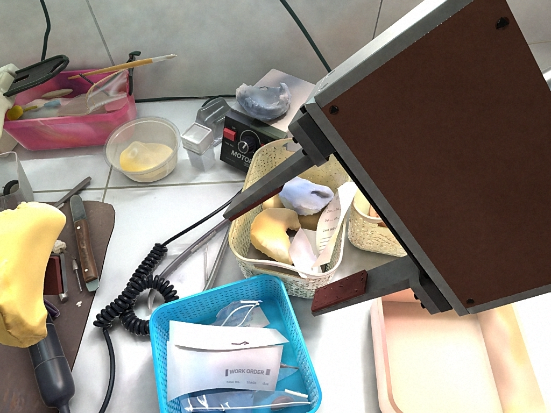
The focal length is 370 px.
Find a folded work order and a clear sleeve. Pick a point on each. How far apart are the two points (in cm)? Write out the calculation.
Folded work order: pixel (223, 353), depth ≈ 34.4 cm
Clear sleeve: pixel (273, 400), depth ≈ 34.4 cm
Offset in the image plane ≈ 6.4 cm
Depth offset = 34.4 − 34.4 = 0.0 cm
Total distance = √(offset in the image plane² + depth offset²) = √(6.4² + 0.0²) = 6.4 cm
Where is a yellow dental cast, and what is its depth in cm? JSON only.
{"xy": [274, 247], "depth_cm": 38.5}
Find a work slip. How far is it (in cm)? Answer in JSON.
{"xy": [330, 225], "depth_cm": 42.0}
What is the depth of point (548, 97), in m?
0.142
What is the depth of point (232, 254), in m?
0.454
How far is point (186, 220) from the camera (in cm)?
48.3
